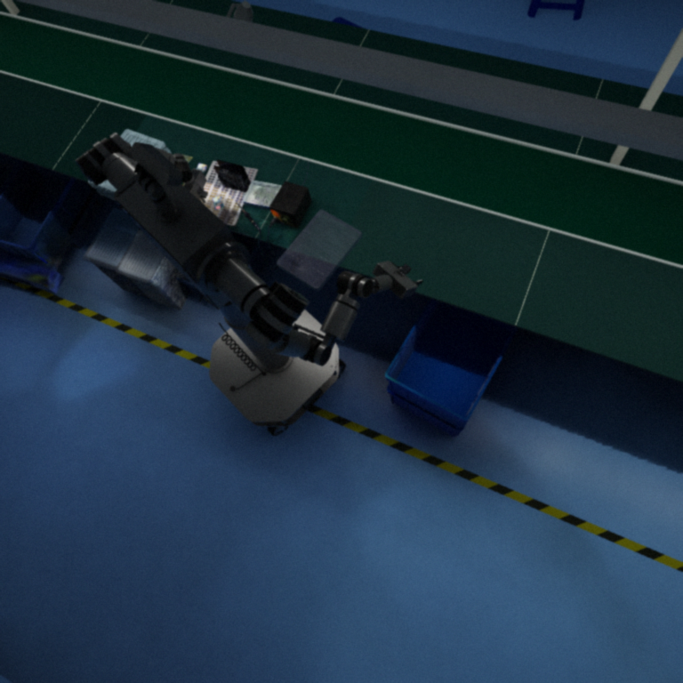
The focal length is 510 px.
1 meter: is the black fume fan seen at (235, 178) farther than that from the camera? Answer yes or no.
Answer:
yes
what depth is the black soldering station seen at (290, 204) at
Answer:
about 2.27 meters
At what distance from the camera does pixel (198, 562) appear?
Answer:
about 2.63 meters
How far does the black fume fan seen at (235, 178) sit from the black soldering station seen at (290, 204)?
Answer:
about 0.30 meters
